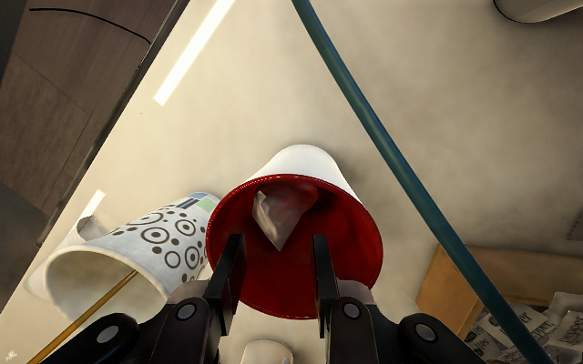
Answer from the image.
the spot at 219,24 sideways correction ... left by 2 inches
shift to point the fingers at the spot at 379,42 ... right by 3 inches and up by 5 inches
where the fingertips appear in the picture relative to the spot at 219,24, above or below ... below
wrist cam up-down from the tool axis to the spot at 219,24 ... up by 5 inches
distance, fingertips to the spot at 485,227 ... 9 inches
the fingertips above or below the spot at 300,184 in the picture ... below
